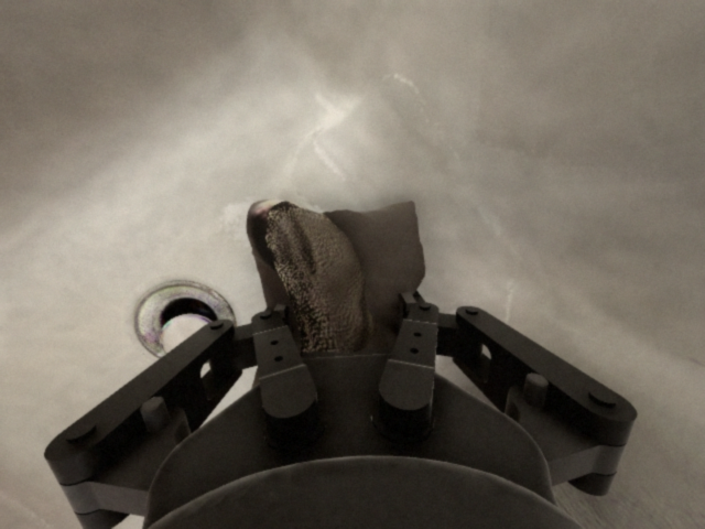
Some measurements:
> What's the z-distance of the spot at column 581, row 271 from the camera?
11.3 centimetres.
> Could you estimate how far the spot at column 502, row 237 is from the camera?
14.1 centimetres.
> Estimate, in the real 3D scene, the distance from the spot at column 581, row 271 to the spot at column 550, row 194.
4.2 centimetres.
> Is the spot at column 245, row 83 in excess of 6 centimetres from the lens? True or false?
True.
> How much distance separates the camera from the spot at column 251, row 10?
9.5 centimetres.
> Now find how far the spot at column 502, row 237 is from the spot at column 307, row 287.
10.9 centimetres.
